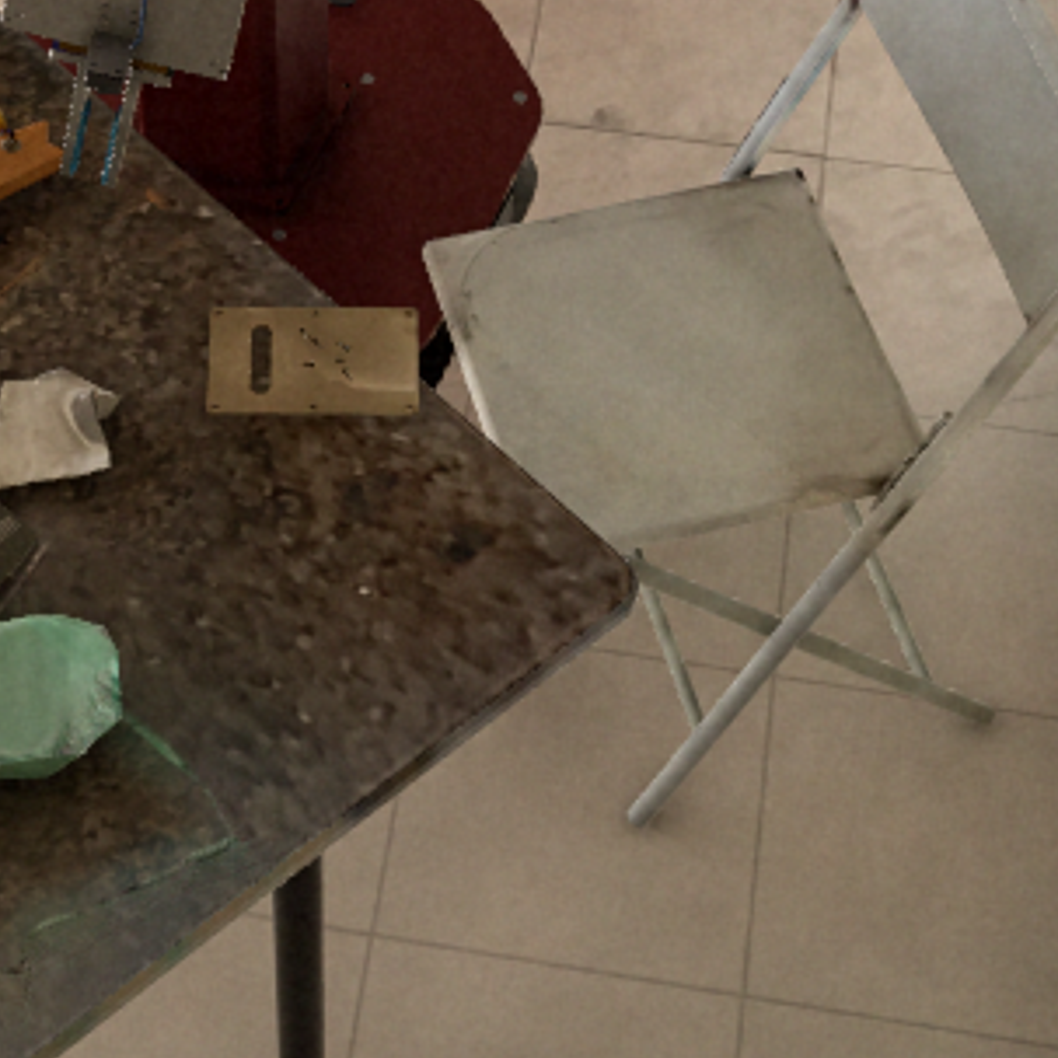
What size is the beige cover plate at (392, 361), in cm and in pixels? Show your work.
Real span ≈ 13.9 cm
Edge pixels: (210, 361), (419, 361)
Apparent span = 419 − 210 = 209 px
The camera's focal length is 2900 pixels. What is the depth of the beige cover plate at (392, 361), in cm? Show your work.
Distance from the camera = focal length × real span / apparent span = 2900 × 13.9 / 209 = 192.9 cm
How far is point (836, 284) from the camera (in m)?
2.402
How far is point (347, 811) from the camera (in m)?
1.720
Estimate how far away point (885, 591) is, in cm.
262.1
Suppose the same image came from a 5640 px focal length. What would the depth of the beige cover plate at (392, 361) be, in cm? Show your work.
Distance from the camera = focal length × real span / apparent span = 5640 × 13.9 / 209 = 375.1 cm
